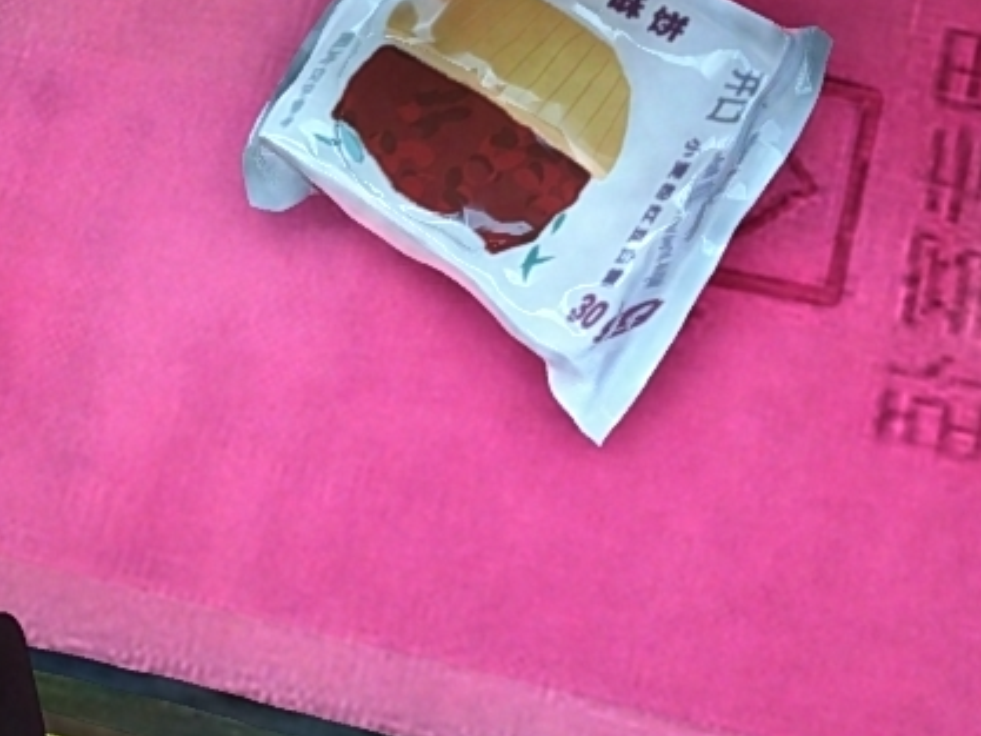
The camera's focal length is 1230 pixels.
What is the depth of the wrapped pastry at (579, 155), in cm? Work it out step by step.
True size ≈ 9.7 cm
Edges: (331, 2), (726, 246)
Size in pixels = √((726 - 331)² + (246 - 2)²) = 464 px
Depth = focal length · true size / size in pixels = 1230 · 9.7 / 464 = 25.7 cm
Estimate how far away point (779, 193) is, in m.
0.276
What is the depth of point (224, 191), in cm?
27.9
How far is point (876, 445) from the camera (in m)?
0.264
